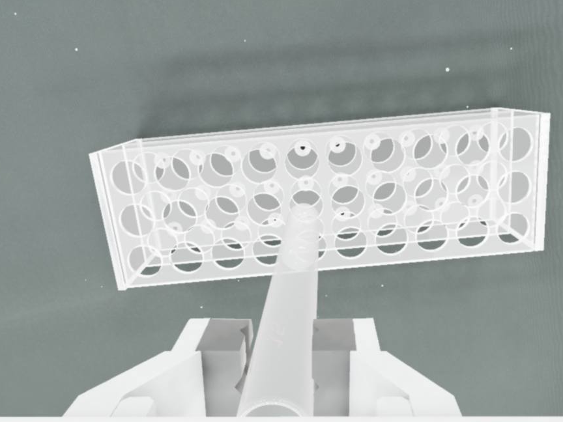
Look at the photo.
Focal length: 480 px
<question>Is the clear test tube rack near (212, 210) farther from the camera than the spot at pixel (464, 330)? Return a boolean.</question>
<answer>False</answer>
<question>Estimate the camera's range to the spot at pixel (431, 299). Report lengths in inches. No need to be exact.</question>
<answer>About 14 inches.</answer>
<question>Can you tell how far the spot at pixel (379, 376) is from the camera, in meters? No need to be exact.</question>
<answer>About 0.09 meters.</answer>
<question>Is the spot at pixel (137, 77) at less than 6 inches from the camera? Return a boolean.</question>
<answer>False</answer>
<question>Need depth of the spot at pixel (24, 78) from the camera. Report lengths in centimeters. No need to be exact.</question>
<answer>About 34 centimeters.</answer>
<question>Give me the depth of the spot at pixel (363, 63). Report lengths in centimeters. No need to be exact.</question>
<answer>About 32 centimeters.</answer>
